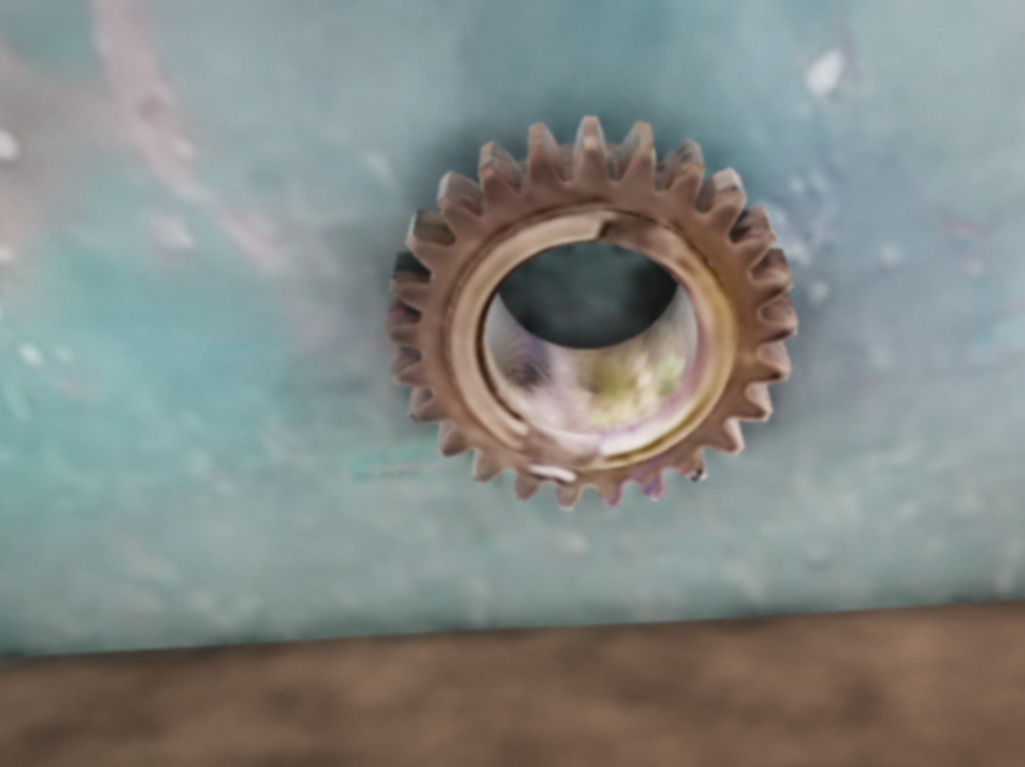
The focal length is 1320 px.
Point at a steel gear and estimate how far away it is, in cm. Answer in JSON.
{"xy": [556, 193], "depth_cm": 22.7}
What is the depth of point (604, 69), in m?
0.25
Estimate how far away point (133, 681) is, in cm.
31.6
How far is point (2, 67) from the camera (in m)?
0.25
